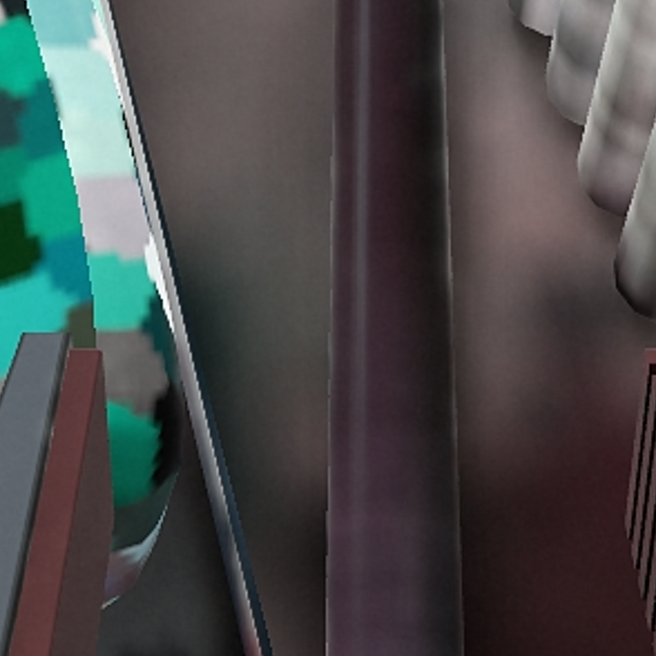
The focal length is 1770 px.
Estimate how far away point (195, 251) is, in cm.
25.4
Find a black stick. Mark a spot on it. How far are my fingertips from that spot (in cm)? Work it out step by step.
Where the fingertips would meet: at (371, 428), depth ≈ 17.1 cm
Black stick: at (420, 652), depth ≈ 20.4 cm
Forward = object depth − fingertip depth = 20.4 − 17.1 = 3.3 cm
Right of the fingertips ≈ 0.7 cm
Down from the fingertips ≈ 3.1 cm
Distance = √(forward² + right² + down²) = √(3.3² + 0.7² + 3.1²) = 4.6 cm
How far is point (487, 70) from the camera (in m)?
0.27
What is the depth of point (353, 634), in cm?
20.7
